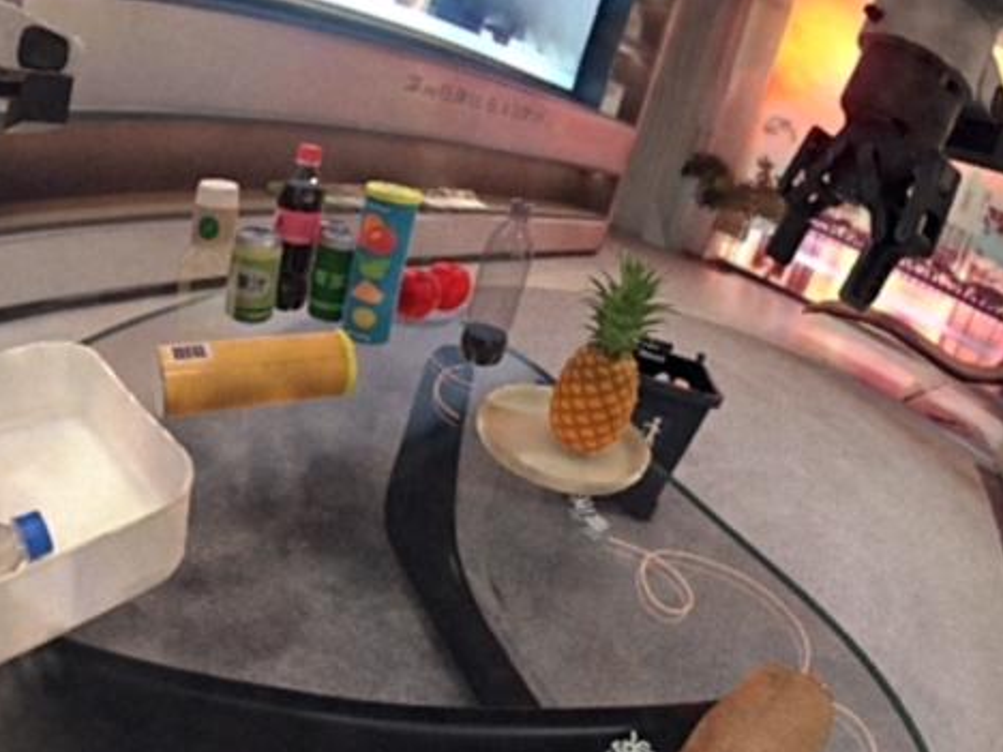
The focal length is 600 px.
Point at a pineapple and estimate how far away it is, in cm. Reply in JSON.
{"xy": [581, 399], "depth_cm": 61.7}
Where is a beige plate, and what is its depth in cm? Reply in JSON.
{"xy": [549, 461], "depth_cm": 62.5}
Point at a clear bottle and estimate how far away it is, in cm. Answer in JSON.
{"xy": [217, 288], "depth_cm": 55.4}
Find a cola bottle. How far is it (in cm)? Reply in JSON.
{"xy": [303, 183], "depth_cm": 70.3}
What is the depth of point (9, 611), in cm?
22.3
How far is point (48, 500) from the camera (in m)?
0.352
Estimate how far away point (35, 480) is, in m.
0.361
